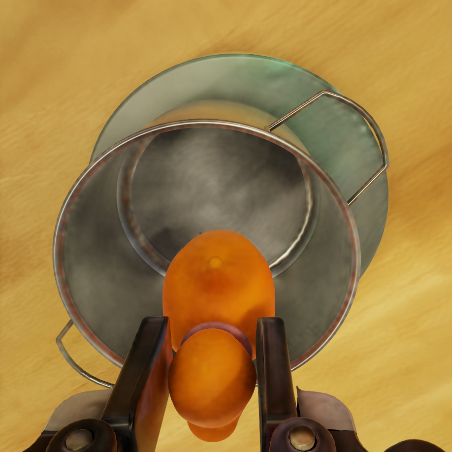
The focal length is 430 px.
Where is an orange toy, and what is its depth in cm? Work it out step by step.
Pixel: (233, 278)
Opposite edges: (218, 229), (218, 441)
Apparent size = 441 − 229 = 212 px
True size ≈ 5.8 cm
Depth = focal length × true size / apparent size = 430 × 5.8 / 212 = 11.8 cm
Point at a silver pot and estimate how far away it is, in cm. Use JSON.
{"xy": [134, 217], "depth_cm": 19.6}
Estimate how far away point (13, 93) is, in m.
0.223
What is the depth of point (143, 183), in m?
0.191
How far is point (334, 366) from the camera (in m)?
0.291
